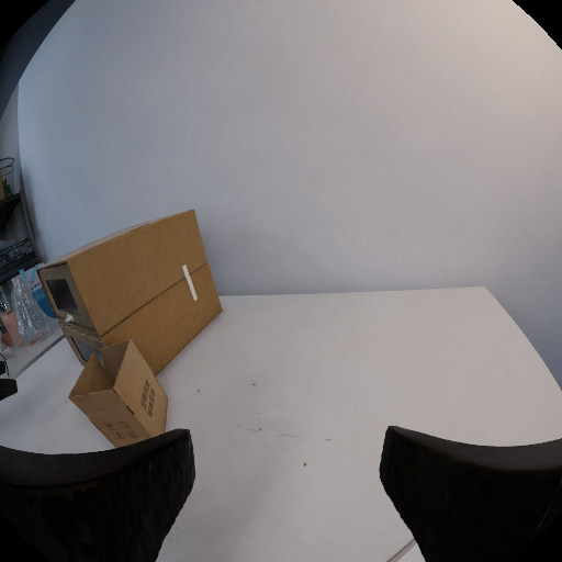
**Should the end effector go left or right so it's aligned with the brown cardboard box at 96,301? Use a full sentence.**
From the hand's current position, the brown cardboard box at 96,301 is to the left.

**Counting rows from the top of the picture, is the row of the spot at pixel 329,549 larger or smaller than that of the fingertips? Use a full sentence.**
The row number is larger for the spot at pixel 329,549.

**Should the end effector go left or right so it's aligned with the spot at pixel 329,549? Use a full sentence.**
From the hand's current position, the spot at pixel 329,549 is to the right.

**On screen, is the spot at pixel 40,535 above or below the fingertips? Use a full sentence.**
In the image, the spot at pixel 40,535 is below the fingertips.

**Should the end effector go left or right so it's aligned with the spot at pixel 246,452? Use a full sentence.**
From the hand's current position, the spot at pixel 246,452 is to the left.

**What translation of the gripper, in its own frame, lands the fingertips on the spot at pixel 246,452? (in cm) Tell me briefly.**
You'd move 4.9 centimetres left, 13.7 centimetres down and 22.8 centimetres forward.

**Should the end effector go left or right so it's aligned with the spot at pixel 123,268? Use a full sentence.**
From the hand's current position, the spot at pixel 123,268 is to the left.

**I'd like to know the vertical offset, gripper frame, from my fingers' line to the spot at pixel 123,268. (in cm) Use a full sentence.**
Viewed through the wrist-mounted camera, the spot at pixel 123,268 is displaced vertically from the gripper's boresight by 12.7 centimetres up.

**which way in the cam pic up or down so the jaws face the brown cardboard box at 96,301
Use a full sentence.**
To aim directly at the brown cardboard box at 96,301, the end effector must shift, in its own camera frame, up.

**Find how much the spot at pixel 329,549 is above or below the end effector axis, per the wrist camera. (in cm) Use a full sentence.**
In the gripper's frame, the spot at pixel 329,549 sits relative to its pointing line, up or down, at 19.5 centimetres down.

